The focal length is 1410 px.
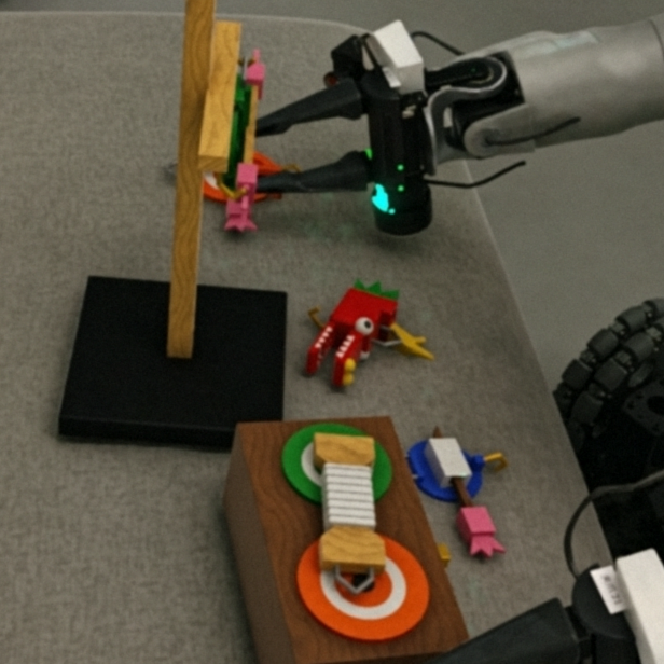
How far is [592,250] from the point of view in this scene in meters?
1.590

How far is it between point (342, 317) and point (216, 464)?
13.2 cm

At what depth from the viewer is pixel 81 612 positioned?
717 mm

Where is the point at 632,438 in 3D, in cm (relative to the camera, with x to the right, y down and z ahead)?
(24.8, 8.7, 117.9)

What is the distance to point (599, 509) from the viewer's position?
46.31 inches

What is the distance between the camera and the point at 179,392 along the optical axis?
810mm

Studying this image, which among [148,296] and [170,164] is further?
[170,164]

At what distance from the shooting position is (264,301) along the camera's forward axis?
2.880 feet

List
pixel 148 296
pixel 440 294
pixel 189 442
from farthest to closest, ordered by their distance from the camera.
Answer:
pixel 440 294, pixel 148 296, pixel 189 442

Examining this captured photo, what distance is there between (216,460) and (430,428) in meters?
0.136

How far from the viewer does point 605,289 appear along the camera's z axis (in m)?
1.542

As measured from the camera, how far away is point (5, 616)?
2.340ft

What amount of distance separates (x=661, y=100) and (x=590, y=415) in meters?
0.374

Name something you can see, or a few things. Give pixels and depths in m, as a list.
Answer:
- reel [344, 473]: 0.698 m
- stand [157, 340]: 0.841 m

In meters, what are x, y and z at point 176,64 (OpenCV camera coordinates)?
(-0.126, -0.217, 1.129)

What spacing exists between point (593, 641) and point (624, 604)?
2.4cm

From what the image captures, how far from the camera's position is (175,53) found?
3.753 ft
